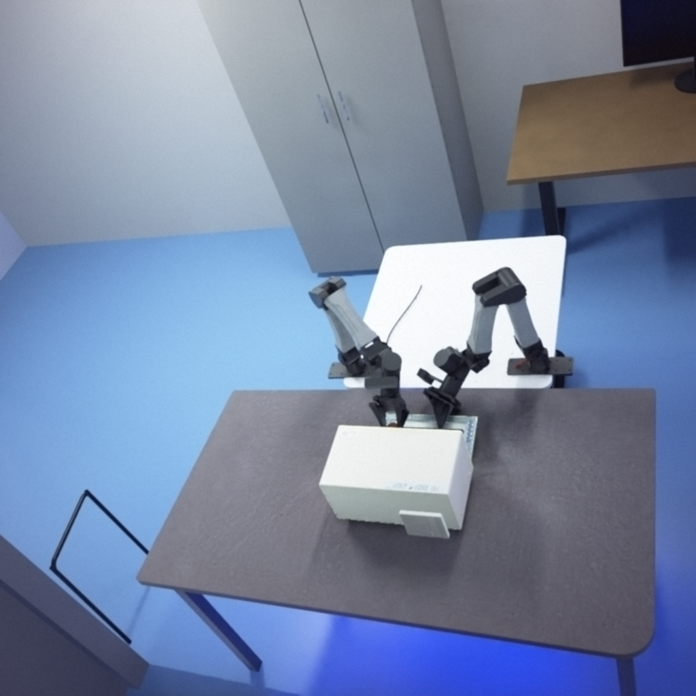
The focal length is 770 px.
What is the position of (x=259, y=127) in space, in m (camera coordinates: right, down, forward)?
(-0.416, -1.035, 3.612)

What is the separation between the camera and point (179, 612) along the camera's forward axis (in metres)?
3.056

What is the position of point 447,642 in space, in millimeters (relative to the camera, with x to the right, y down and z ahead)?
(344, 1018, 2662)

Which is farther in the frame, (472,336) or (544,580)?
(472,336)

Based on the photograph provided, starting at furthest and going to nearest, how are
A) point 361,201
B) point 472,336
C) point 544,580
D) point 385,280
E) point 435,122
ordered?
point 361,201 > point 435,122 > point 385,280 > point 472,336 > point 544,580

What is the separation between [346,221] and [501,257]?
50.74 inches

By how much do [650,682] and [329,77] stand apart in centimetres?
260.9

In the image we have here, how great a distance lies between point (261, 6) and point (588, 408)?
2.115 meters

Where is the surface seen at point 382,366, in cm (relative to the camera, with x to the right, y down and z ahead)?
(9.6, 5.1, 216.1)

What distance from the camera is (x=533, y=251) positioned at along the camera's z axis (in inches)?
109.04

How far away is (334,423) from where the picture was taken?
2.476m

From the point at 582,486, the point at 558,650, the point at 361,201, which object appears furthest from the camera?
the point at 361,201

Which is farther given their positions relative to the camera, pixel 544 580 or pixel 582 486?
pixel 582 486

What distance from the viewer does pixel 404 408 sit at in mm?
2194

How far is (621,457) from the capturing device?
209.1 cm

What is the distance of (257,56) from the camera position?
333.8 centimetres

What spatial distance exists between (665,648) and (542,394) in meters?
0.927

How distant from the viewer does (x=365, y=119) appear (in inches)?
135.61

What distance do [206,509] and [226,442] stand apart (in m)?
0.254

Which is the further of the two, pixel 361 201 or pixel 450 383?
pixel 361 201

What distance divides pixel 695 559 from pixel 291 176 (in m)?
2.434

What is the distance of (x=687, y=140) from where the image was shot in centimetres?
299.8

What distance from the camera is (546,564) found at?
1944mm
